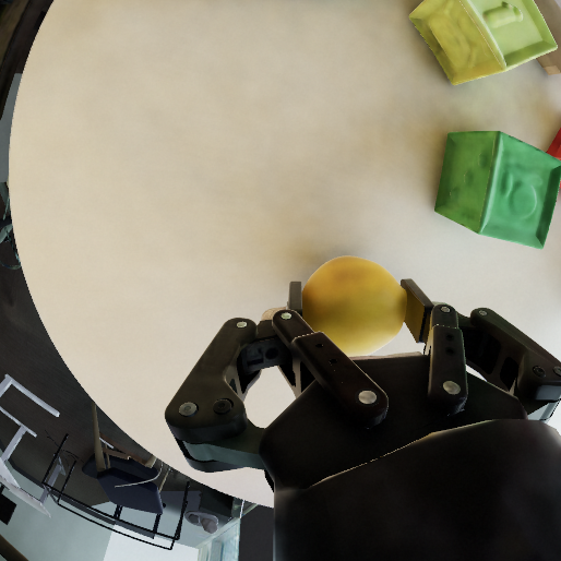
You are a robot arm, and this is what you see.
Input: which one closer to camera, pixel x=180, y=83 or the green cube near x=500, y=168?
(A) pixel x=180, y=83 (B) the green cube near x=500, y=168
Output: B
Input: Tell me how far into the scene pixel x=366, y=130 sits, measured from the camera.
(A) 0.151 m (B) 0.221 m
Output: A
Input: What's the camera's distance to the yellow-green cube near x=468, y=33?
(A) 0.088 m (B) 0.139 m
Output: A
Input: Assess if pixel x=462, y=416 is at a larger distance from the camera than pixel x=160, y=371.
(A) No (B) Yes
Output: A
Input: Pixel x=154, y=437 or pixel x=262, y=95, farther from camera?
(A) pixel x=154, y=437 (B) pixel x=262, y=95
Output: A
